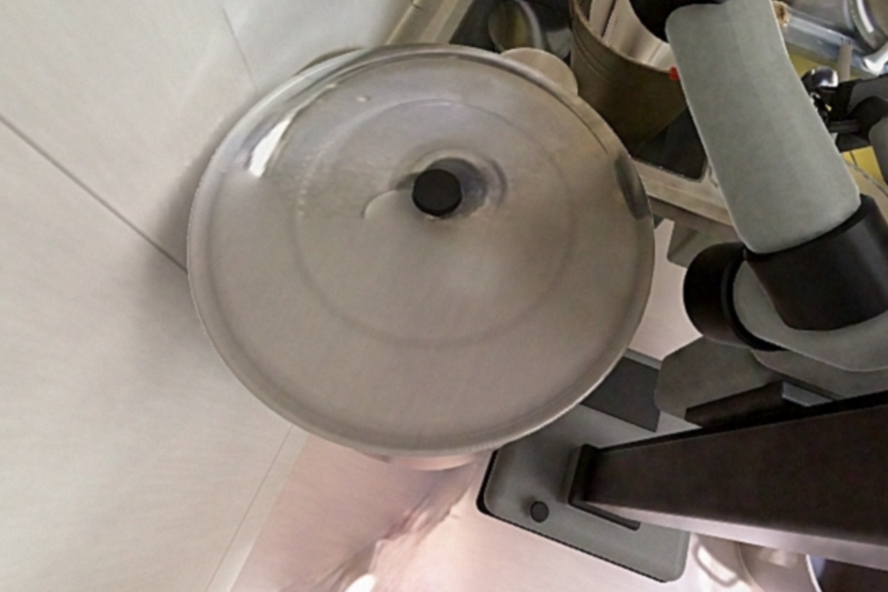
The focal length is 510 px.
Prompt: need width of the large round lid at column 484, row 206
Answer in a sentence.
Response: It measures about 453 millimetres.

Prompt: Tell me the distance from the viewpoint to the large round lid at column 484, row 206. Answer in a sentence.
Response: Its depth is about 507 millimetres.

